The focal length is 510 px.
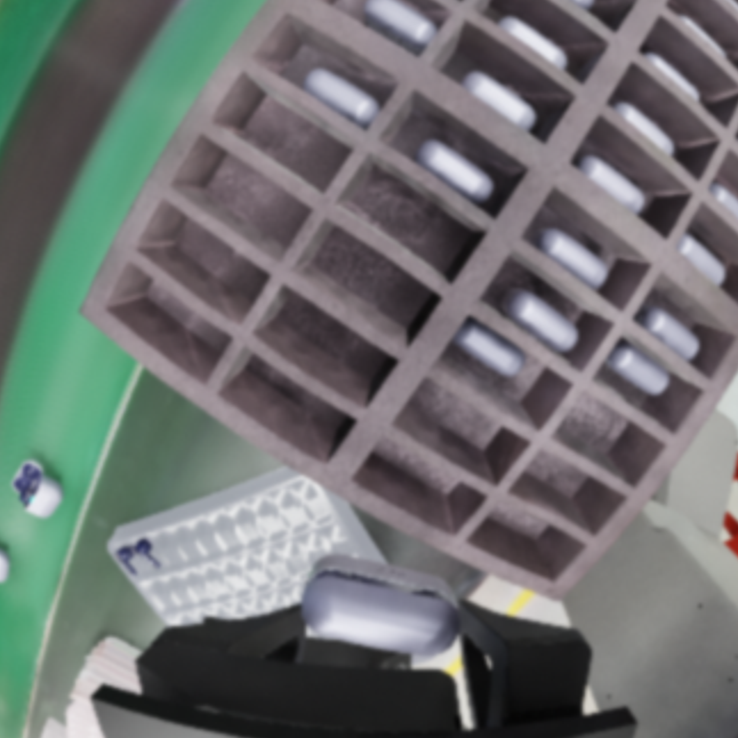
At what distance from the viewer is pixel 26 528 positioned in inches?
19.89

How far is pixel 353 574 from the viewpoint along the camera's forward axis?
0.183 meters

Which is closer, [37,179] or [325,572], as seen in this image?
[325,572]

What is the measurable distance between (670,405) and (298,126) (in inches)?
14.40

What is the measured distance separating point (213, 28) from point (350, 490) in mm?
388

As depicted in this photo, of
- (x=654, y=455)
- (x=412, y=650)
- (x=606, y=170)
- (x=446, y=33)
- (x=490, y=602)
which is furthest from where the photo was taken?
(x=490, y=602)

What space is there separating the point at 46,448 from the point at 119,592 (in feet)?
0.604

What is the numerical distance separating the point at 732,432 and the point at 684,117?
2.628ft

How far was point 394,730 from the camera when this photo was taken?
8.0cm

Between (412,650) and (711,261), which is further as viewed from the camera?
(711,261)

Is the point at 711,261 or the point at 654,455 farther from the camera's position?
the point at 654,455

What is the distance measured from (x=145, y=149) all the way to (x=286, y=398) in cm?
24.4

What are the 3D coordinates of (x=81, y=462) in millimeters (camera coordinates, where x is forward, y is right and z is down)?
(467, -297, 109)

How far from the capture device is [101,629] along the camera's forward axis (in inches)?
21.02

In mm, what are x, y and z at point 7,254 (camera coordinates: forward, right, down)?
(414, -367, -94)

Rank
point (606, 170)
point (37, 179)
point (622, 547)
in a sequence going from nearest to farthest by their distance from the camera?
point (606, 170), point (37, 179), point (622, 547)

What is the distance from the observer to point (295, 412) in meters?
0.396

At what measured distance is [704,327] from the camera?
13.93 inches

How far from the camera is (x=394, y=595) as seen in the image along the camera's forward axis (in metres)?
0.172

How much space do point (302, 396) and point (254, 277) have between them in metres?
0.101

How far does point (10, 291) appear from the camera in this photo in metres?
0.424

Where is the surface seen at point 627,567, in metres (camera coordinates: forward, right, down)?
(0.510, 0.288, 0.245)

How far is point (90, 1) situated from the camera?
1.116 ft
